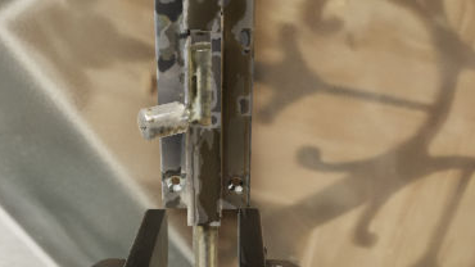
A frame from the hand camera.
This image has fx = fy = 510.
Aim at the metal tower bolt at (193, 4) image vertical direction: up
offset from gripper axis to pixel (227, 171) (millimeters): right by 8; up by 11
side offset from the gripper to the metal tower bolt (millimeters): left by 3
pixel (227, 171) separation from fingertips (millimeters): 32
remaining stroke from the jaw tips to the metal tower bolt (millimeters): 8
